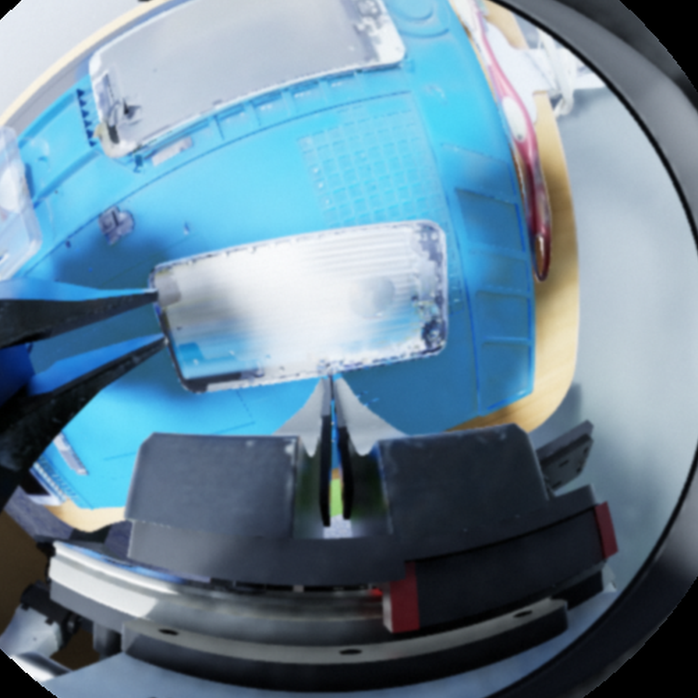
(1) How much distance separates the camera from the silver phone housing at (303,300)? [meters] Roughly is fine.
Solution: Roughly 0.16 meters
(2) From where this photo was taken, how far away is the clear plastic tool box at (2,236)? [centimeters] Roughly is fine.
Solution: Roughly 9 centimeters
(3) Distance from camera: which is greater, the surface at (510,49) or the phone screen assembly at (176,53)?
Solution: The surface at (510,49)
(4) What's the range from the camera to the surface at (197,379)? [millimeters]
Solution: Roughly 165 millimeters
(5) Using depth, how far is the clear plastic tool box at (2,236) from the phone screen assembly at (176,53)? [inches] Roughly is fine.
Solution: Roughly 6 inches
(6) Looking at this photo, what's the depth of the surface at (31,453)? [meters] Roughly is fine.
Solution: Roughly 0.06 meters
